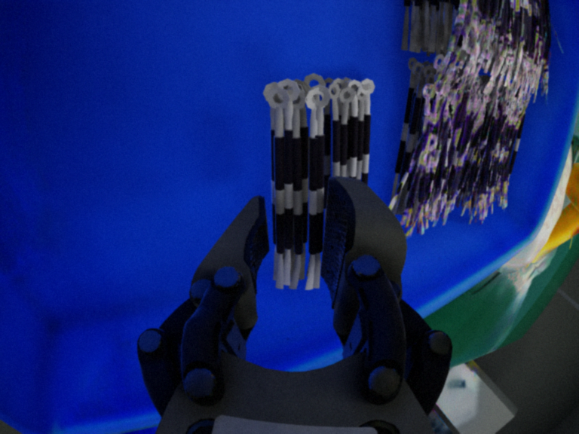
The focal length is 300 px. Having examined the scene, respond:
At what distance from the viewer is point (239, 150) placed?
5.57 inches

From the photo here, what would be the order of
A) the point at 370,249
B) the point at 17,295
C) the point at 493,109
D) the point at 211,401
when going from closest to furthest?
the point at 211,401 → the point at 370,249 → the point at 17,295 → the point at 493,109

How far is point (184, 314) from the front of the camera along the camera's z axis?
90mm

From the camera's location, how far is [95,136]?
108 mm

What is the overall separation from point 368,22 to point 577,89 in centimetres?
19.5

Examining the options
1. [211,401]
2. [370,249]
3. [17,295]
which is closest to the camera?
[211,401]

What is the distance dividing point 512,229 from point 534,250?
0.16 meters

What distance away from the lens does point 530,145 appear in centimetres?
20.4

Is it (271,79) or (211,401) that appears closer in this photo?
(211,401)

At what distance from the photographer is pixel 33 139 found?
9.4 centimetres

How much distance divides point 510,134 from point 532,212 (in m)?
0.09

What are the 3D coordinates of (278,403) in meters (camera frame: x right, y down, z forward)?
(-0.003, 0.045, 0.062)

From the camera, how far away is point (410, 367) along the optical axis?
7.6 cm

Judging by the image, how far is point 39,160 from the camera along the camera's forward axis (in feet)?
0.33

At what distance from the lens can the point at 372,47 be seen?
0.14 m

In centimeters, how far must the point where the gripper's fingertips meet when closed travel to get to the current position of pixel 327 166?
4.0

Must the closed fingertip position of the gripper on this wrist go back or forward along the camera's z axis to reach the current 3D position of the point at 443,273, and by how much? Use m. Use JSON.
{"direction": "forward", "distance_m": 0.053}

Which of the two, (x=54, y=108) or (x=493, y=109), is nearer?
(x=54, y=108)

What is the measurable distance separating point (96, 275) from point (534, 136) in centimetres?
35.0

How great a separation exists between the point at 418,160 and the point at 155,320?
7.17 inches

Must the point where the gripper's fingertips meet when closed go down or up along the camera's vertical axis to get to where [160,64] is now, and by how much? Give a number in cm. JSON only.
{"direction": "up", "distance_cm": 5.6}

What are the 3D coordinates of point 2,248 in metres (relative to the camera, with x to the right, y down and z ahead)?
(-0.152, 0.017, 0.105)

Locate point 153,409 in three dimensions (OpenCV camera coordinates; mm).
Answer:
(-68, 97, 116)

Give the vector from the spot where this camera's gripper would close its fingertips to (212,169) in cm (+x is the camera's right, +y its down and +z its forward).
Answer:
(-4.1, -1.6, 0.7)

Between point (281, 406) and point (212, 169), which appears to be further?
point (212, 169)

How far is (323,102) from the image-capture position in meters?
0.10

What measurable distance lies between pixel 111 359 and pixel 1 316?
0.221ft
